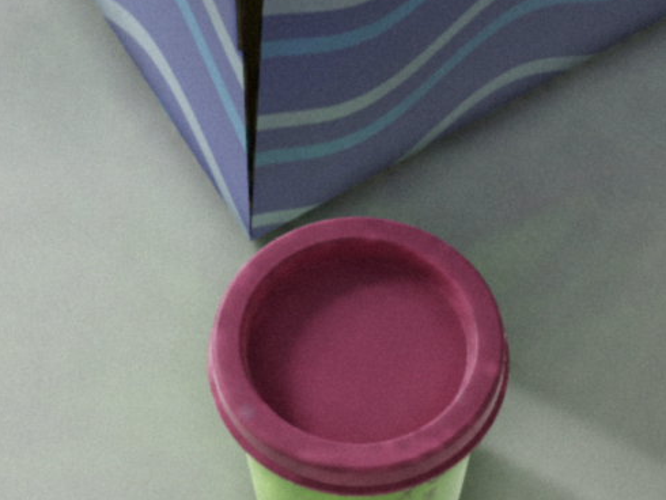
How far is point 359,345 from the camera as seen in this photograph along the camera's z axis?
1.224 ft

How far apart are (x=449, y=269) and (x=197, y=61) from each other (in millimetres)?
76

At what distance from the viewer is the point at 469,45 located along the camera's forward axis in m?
0.429

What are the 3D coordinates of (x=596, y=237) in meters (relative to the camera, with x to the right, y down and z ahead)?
(0.054, -0.003, 0.445)

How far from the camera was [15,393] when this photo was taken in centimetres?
42.7

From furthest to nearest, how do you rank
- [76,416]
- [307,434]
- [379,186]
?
1. [379,186]
2. [76,416]
3. [307,434]

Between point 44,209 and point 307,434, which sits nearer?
point 307,434

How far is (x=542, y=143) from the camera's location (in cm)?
45.8

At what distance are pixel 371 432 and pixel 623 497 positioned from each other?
7.2 cm

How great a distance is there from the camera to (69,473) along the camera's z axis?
41.8cm

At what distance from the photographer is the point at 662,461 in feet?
1.373

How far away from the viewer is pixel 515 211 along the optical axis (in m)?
0.449

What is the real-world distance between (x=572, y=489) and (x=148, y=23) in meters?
0.127

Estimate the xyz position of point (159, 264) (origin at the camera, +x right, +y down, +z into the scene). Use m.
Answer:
(-0.035, 0.003, 0.442)

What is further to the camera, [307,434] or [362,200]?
[362,200]

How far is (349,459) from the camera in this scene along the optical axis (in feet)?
1.170

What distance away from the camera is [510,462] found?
41.9cm

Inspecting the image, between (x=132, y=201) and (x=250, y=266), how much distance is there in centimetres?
8.0

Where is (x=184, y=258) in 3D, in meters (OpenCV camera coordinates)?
(-0.030, 0.002, 0.443)

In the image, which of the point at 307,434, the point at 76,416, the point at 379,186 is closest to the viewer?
the point at 307,434

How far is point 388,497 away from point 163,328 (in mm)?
80

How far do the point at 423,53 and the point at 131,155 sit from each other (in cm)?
7.2
